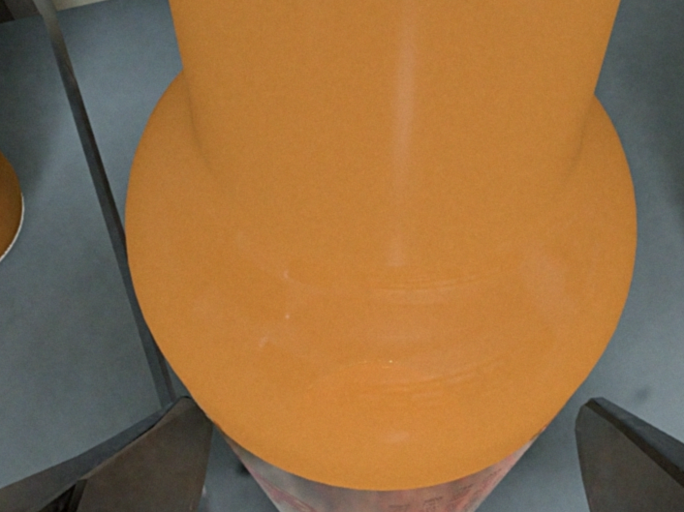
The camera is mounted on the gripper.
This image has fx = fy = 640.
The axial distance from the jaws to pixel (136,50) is 17.1 cm.
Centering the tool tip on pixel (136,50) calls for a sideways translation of 10.1 cm left.
